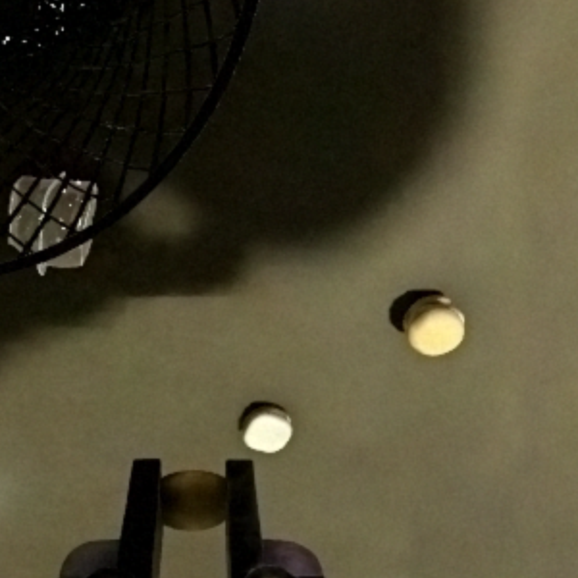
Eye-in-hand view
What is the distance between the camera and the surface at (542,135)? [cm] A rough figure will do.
27 cm

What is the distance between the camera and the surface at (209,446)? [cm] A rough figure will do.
34 cm

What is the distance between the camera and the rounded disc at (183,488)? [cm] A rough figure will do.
15 cm

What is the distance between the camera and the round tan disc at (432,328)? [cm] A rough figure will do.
28 cm

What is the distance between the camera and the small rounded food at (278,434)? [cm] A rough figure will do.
32 cm

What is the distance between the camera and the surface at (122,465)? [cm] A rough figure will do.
34 cm

